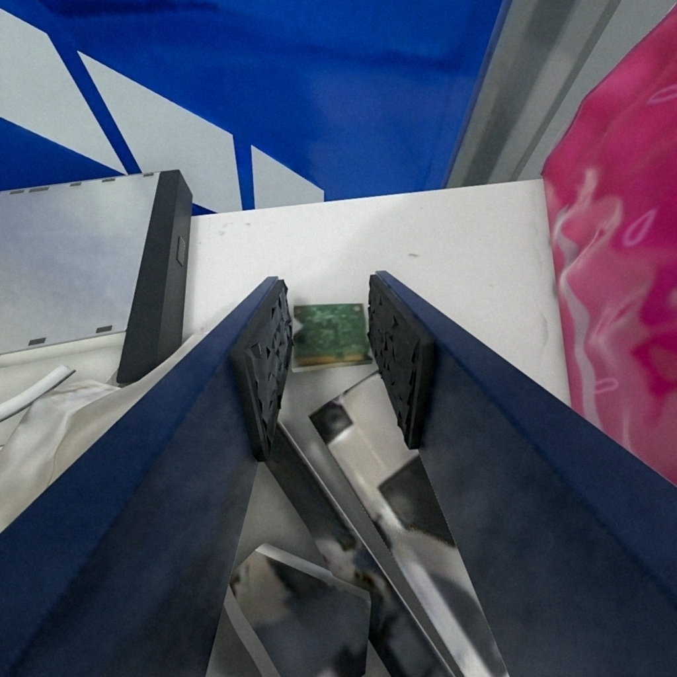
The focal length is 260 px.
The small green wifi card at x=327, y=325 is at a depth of 9.7 cm.
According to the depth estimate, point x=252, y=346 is 4.6 cm from the camera.
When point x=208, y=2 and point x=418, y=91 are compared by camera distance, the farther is point x=418, y=91.
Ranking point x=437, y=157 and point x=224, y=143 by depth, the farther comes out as point x=437, y=157.
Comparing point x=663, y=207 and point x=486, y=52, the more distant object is point x=486, y=52.
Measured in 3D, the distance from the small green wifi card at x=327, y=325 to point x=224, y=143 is 13.0 cm.
